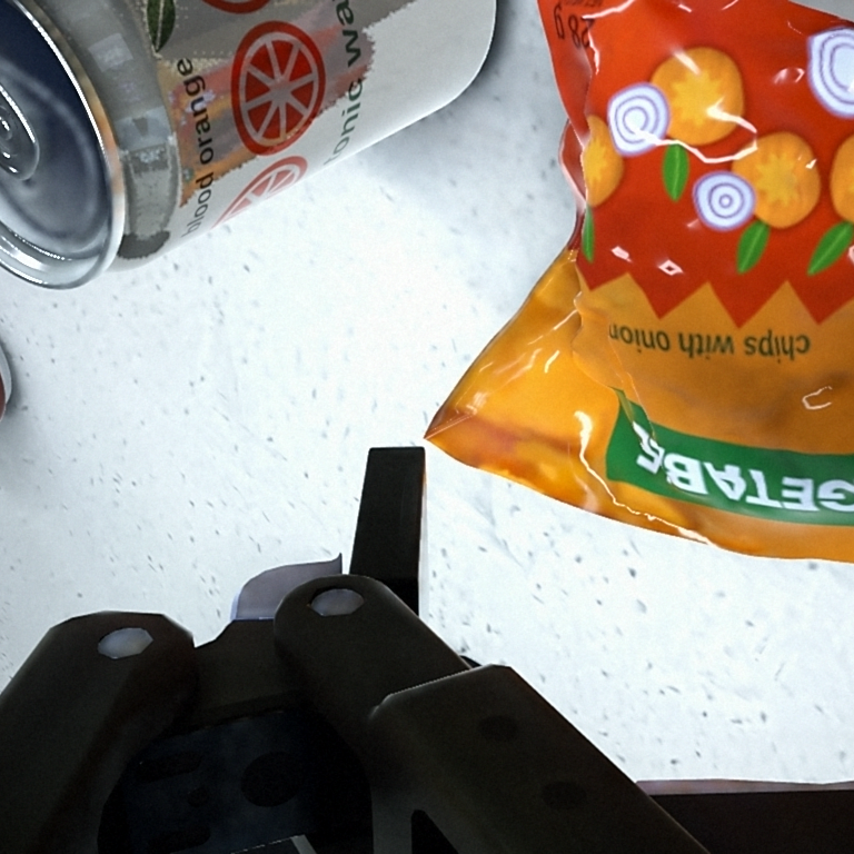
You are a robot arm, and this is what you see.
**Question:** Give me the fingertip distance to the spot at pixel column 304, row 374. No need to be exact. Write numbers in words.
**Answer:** Twenty-one centimetres

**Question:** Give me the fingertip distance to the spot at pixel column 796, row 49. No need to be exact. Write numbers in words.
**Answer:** Seven centimetres

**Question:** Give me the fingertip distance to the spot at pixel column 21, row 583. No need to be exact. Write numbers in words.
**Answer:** Forty-four centimetres

